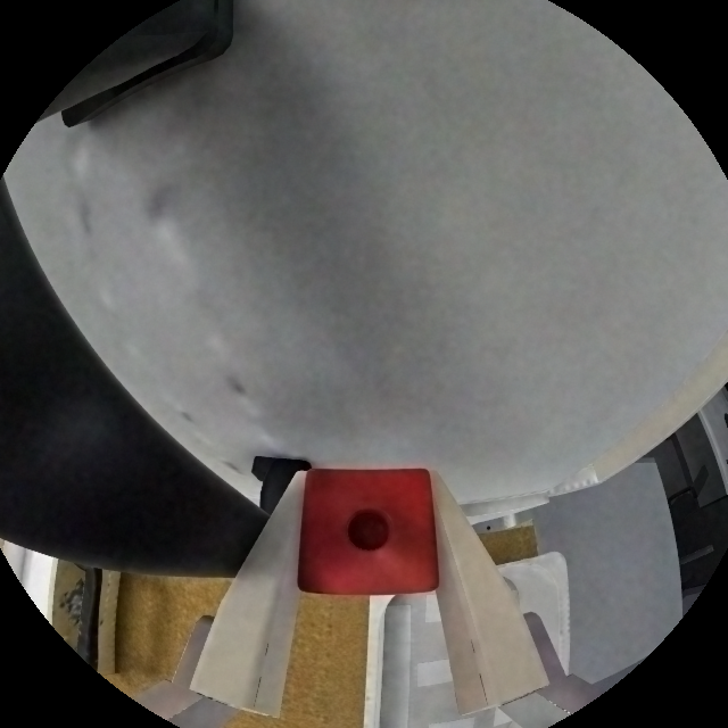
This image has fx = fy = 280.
What is the true 3D distance from the spot at (325,393) to the red block at (385,549)? Measure in centimetres. Leave out the unit.
5.2

Find the real distance, not the image one, between the spot at (538,477) and the spot at (555,192). Measure in centimetres. Leave out the unit.
20.8

Distance of the red block at (385,549) from the lens? Measure in centimetres. Leave out the unit.
5.7

What's the distance to the spot at (568,514) from the camera position? Measure in centimetres. Leave out the unit.
55.8

